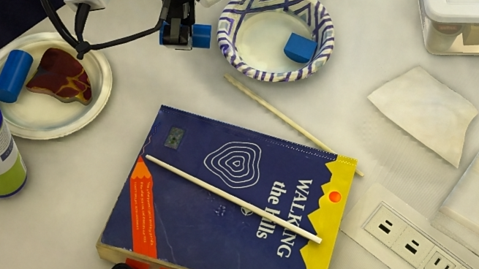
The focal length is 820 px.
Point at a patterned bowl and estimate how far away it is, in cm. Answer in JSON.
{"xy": [259, 21], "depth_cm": 109.5}
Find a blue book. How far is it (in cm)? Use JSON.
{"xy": [160, 239], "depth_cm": 87.6}
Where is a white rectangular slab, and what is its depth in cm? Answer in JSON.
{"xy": [473, 218], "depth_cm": 96.9}
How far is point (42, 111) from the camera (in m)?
0.988
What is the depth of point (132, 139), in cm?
98.5
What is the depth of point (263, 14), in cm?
109.7
